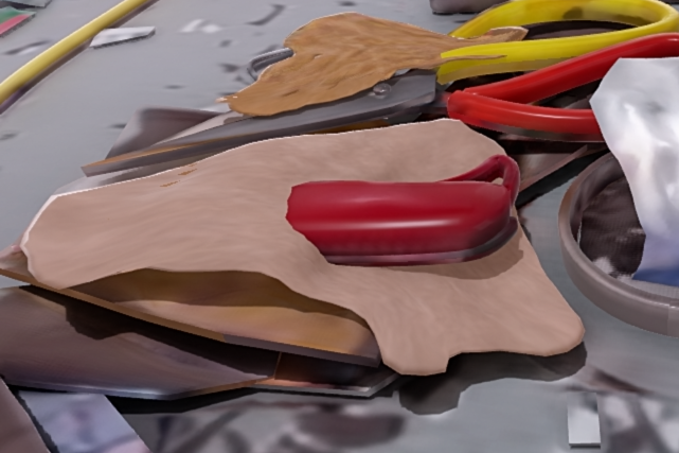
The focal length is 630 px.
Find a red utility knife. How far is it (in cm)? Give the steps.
Position in the image: (416, 227)
Edges: (301, 234), (514, 203)
Span in the image = √((514 - 301)² + (234 - 203)²) = 215 px
Real span ≈ 6.3 cm
Distance from the camera = focal length × real span / span in the image = 630 × 6.3 / 215 = 18.5 cm
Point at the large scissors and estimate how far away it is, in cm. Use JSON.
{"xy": [412, 92], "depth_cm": 25.2}
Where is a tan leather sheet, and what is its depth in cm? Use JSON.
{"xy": [479, 306], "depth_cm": 18.1}
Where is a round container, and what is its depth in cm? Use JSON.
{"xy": [595, 283], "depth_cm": 18.0}
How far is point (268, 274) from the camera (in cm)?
17.7
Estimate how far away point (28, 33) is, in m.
0.469
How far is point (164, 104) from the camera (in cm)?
34.2
